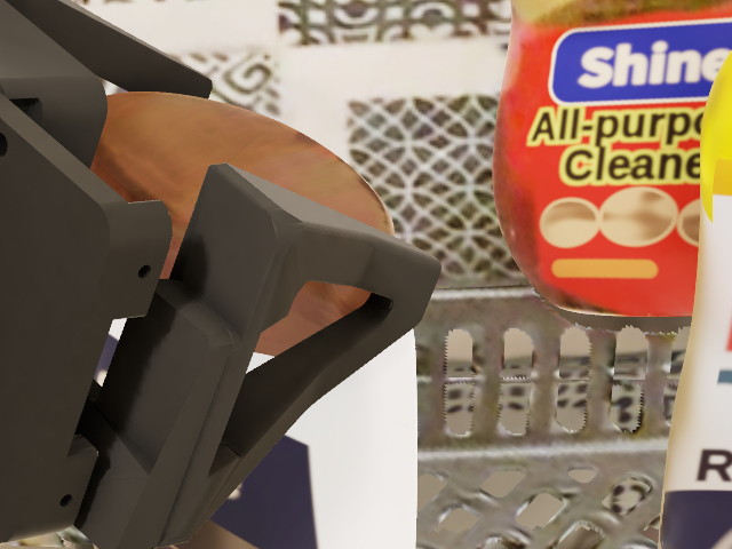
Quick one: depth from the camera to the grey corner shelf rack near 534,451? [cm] Measured from the camera, the grey corner shelf rack near 534,451 is 81.7 cm away.
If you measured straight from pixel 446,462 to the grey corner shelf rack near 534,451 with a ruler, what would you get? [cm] The Euclidean distance from pixel 446,462 to the grey corner shelf rack near 534,451 measures 3.0 cm.
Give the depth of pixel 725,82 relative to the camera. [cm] Pixel 725,82 appears at a camera distance of 64.4 cm.
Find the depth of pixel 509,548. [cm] Measured from the camera, pixel 509,548 is 78.7 cm away.
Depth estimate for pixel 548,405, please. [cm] Pixel 548,405 is at a depth of 80.6 cm.
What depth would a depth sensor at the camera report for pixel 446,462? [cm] From the viewpoint of this photo, pixel 446,462 is 81.3 cm away.
